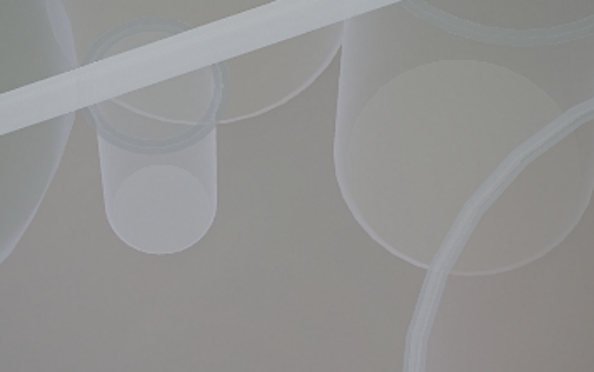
If you stretched a string from pixel x=204, y=334 straight to pixel x=39, y=222, how long would it be, in cm?

2.9

Camera distance of pixel x=371, y=369, in cm?

36.4

Give me the depth of pixel x=204, y=334. In cm, please.

36.5

In this picture, how far from the camera is pixel x=102, y=356, in cm?

36.3

